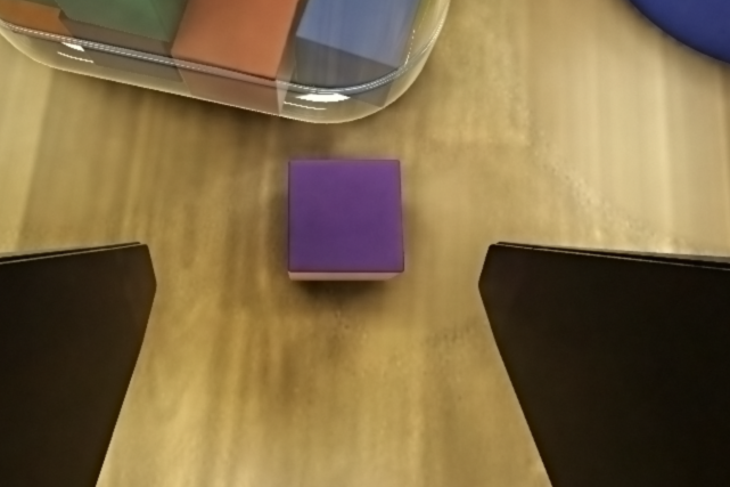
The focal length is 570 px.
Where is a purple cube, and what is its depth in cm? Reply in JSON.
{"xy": [328, 208], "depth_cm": 12.5}
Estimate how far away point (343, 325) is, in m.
0.145
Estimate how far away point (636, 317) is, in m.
0.061
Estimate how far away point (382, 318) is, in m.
0.145
